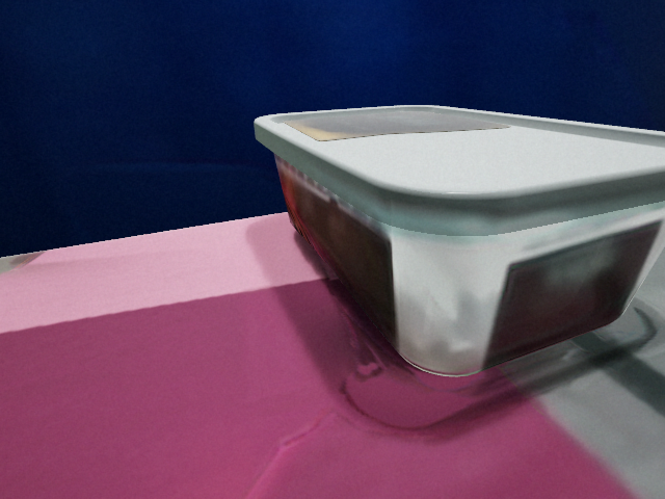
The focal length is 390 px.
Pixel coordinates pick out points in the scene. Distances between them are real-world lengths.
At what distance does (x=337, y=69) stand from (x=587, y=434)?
0.794ft

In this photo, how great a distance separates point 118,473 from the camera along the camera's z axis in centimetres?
8.9

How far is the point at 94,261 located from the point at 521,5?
0.34 m

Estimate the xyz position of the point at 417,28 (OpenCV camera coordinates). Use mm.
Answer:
(59, -153, 271)

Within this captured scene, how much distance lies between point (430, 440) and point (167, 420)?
67 millimetres

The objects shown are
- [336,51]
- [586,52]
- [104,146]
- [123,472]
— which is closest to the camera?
[123,472]

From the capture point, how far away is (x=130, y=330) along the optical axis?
0.453ft

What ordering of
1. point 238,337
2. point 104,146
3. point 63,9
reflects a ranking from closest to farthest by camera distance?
point 238,337
point 63,9
point 104,146

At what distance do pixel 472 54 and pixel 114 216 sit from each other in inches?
10.94

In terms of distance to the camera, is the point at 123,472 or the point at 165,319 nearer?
the point at 123,472

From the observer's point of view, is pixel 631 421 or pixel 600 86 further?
pixel 600 86

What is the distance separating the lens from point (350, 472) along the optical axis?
0.09 meters

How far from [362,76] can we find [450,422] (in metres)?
0.24

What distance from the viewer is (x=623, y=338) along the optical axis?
0.13 metres

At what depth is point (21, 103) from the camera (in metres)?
0.21

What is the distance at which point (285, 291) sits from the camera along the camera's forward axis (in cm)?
15.8

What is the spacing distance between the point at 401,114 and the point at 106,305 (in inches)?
6.76

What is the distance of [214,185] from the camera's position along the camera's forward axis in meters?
0.26

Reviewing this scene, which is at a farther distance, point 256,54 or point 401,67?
point 401,67

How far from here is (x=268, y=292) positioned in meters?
0.16

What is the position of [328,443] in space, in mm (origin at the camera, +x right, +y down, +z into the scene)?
(-1, 47, 95)

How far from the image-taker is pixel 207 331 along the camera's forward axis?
0.14 metres

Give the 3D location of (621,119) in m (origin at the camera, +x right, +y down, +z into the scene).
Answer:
(0.285, -0.128, 0.384)
